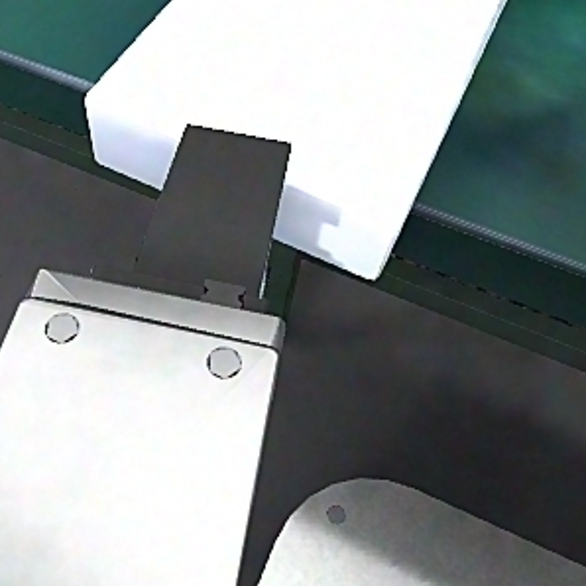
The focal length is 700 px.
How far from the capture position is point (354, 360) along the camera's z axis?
3.413 ft

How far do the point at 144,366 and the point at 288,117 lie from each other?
13.0cm

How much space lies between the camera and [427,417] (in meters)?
1.01

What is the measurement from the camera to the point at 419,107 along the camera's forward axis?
0.23 m

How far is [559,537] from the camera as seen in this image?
3.106 feet

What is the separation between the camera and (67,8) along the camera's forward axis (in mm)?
280

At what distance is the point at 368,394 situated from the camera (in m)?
1.02

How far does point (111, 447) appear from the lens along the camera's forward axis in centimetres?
10.1

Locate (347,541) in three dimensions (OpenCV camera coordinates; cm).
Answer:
(3.5, 16.9, 49.3)

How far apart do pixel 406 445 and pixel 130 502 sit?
3.017 feet

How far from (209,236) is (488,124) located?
0.15 m

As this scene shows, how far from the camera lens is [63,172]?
45.54 inches

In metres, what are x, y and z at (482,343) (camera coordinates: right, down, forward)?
(0.278, 0.073, 1.082)

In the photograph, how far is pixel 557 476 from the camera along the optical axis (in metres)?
0.99

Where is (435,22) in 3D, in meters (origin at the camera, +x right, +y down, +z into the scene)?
(0.050, -0.096, 0.250)
